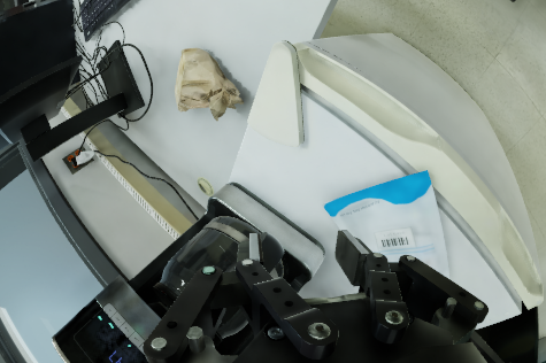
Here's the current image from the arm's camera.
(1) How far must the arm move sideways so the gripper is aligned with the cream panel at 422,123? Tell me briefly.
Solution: 13.5 centimetres to the right, roughly.
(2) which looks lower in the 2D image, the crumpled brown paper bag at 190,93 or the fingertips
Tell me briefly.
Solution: In the 2D image, the fingertips appear lower than the crumpled brown paper bag at 190,93.
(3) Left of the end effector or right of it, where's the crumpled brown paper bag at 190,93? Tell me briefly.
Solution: From what I can see, left.
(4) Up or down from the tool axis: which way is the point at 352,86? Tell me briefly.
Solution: You'd move up.
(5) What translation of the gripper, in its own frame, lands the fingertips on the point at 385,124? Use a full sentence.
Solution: Shift 9.9 centimetres to the right, 8.7 centimetres up and 7.0 centimetres forward.
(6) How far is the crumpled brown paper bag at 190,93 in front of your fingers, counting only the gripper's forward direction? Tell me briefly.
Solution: That'd be 32.4 centimetres.
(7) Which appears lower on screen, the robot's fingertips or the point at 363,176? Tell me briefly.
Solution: The robot's fingertips are lower in the image.
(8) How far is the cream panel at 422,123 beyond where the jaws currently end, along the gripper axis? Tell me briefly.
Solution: 5.5 centimetres or so.
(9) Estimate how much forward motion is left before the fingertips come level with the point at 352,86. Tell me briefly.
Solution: 9.4 centimetres or so.
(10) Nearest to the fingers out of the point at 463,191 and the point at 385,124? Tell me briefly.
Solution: Go with the point at 385,124.
